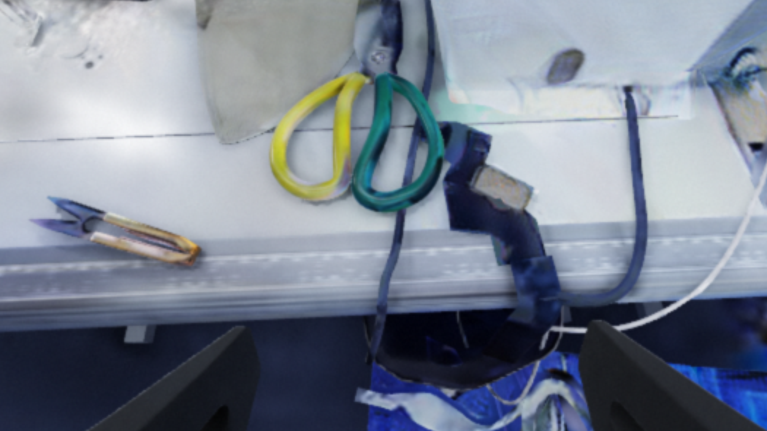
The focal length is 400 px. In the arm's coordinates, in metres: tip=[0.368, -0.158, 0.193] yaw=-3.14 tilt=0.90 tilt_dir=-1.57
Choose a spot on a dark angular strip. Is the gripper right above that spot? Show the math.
Dark angular strip: at (490, 208)
Where the gripper would land: (417, 362)
Offset right in the image ≈ 0.046 m
Offset up in the image ≈ 0.092 m
Image right, in the arm's axes = (cos(yaw), sin(yaw)) = (cos(-3.14), sin(-3.14)) = (-1.000, -0.002)
Image up, in the arm's axes = (-sin(yaw), cos(yaw)) = (0.002, -1.000)
Move = offset right × image right + offset up × image up = 0.046 × (-1.000, -0.002) + 0.092 × (0.002, -1.000) = (-0.046, -0.092) m
Goal = tip + move = (0.368, -0.158) + (-0.046, -0.092) = (0.322, -0.250) m
Length of the move = √((-0.046)² + (-0.092)²) = 0.103 m
Lined up (within 0.02 m)? 0.103 ≥ 0.02, so no
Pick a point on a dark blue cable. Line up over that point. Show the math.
Dark blue cable: at (640, 247)
Where the gripper would land: (417, 362)
Offset right in the image ≈ 0.140 m
Offset up in the image ≈ 0.066 m
Image right, in the arm's axes = (cos(yaw), sin(yaw)) = (cos(-3.14), sin(-3.14)) = (-1.000, -0.002)
Image up, in the arm's axes = (-sin(yaw), cos(yaw)) = (0.002, -1.000)
Move = offset right × image right + offset up × image up = 0.140 × (-1.000, -0.002) + 0.066 × (0.002, -1.000) = (-0.140, -0.066) m
Goal = tip + move = (0.368, -0.158) + (-0.140, -0.066) = (0.228, -0.224) m
Length of the move = √((-0.140)² + (-0.066)²) = 0.155 m
Lined up before the move (within 0.02 m)? 0.155 ≥ 0.02, so no
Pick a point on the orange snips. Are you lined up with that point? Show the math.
Orange snips: at (91, 212)
Where the gripper would land: (417, 362)
Offset right in the image ≈ -0.214 m
Offset up in the image ≈ 0.088 m
Image right, in the arm's axes = (cos(yaw), sin(yaw)) = (cos(-3.14), sin(-3.14)) = (-1.000, -0.002)
Image up, in the arm's axes = (-sin(yaw), cos(yaw)) = (0.002, -1.000)
Move = offset right × image right + offset up × image up = -0.214 × (-1.000, -0.002) + 0.088 × (0.002, -1.000) = (0.214, -0.088) m
Goal = tip + move = (0.368, -0.158) + (0.214, -0.088) = (0.582, -0.246) m
Length of the move = √(0.214² + (-0.088)²) = 0.231 m
Lined up (within 0.02 m)? 0.231 ≥ 0.02, so no
